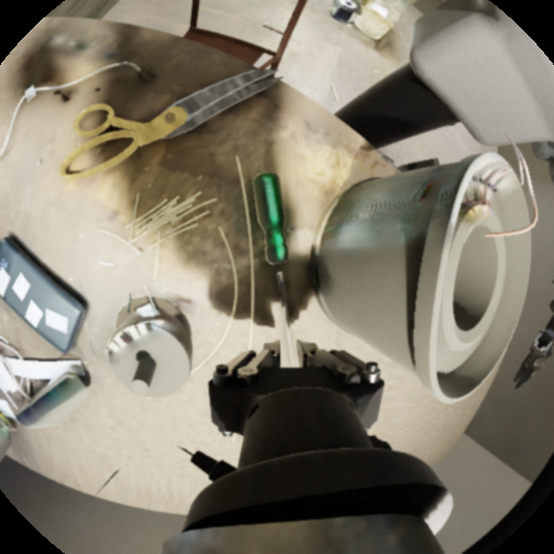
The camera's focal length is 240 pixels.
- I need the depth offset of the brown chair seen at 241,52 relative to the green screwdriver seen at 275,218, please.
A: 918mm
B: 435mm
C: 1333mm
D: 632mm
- B
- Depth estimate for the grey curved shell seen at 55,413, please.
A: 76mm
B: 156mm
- B
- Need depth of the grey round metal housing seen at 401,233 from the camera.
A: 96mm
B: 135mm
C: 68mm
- B
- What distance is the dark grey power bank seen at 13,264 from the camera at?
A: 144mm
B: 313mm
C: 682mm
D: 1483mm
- A
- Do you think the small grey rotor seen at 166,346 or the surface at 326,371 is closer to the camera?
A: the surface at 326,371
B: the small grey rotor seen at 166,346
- A
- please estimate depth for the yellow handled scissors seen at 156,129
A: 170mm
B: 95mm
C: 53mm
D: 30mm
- A
